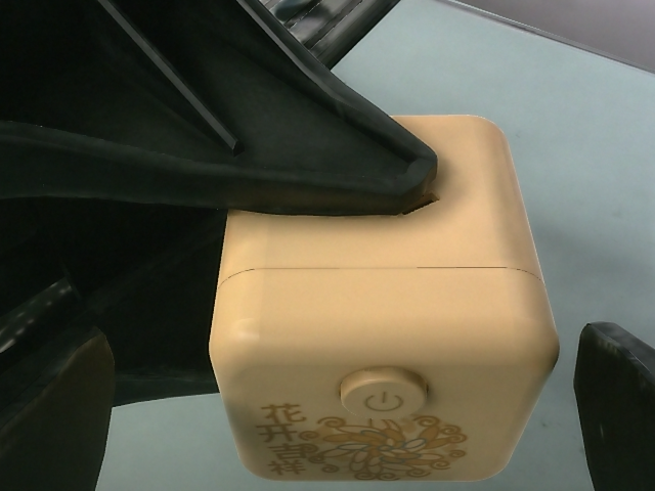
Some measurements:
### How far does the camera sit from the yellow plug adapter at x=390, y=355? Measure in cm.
10.2 cm

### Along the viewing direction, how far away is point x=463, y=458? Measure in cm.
13.0 cm

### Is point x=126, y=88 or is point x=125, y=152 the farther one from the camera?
point x=126, y=88

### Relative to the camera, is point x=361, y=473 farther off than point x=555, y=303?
no

